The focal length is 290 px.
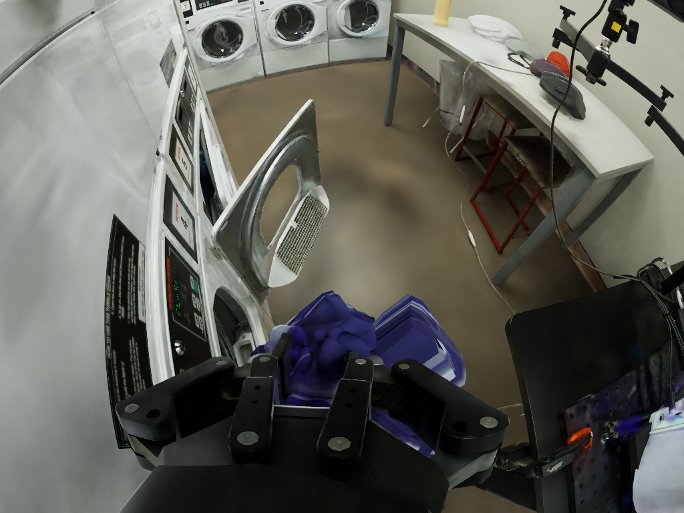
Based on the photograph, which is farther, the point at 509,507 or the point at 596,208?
the point at 596,208

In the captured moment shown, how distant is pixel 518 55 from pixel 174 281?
6.079ft

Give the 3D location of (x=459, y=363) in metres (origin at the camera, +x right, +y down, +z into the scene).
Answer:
(0.084, 0.076, 0.190)

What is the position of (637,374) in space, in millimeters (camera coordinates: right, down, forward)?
(445, 178, 257)

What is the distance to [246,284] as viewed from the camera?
0.84m

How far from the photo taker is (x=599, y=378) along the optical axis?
0.28 metres

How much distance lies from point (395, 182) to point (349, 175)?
307 millimetres

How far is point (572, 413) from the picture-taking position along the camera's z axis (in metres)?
0.25

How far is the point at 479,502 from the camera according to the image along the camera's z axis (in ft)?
3.11

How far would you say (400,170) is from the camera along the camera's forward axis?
193.0 cm

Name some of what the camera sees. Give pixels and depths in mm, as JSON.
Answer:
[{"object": "stool", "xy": [540, 169], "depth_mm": 1154}, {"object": "machine door", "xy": [216, 172], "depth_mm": 709}]

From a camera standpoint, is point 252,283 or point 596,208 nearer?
point 252,283

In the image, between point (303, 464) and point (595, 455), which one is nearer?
point (303, 464)

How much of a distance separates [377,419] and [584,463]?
1.106 feet

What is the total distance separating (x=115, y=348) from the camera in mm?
195

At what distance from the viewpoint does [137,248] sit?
0.957 feet

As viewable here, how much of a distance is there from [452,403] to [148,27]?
0.76 meters

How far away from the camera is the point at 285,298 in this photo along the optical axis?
1474mm
